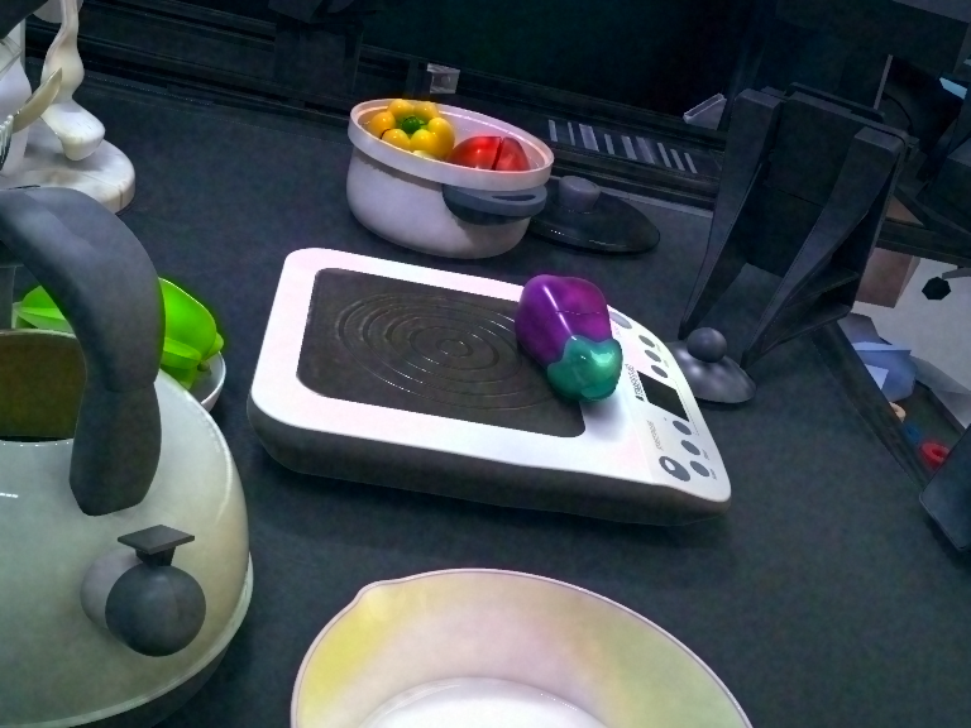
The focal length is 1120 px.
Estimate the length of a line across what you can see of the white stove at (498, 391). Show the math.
Real size ≈ 18.3 cm
Edges: (259, 351), (706, 426)
Size in the image = √((706 − 259)² + (426 − 351)²) = 453 px
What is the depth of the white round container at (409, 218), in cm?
63.4
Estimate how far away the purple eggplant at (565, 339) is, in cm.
45.1
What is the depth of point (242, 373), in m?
0.463
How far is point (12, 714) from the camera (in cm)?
26.0
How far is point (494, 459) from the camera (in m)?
0.386
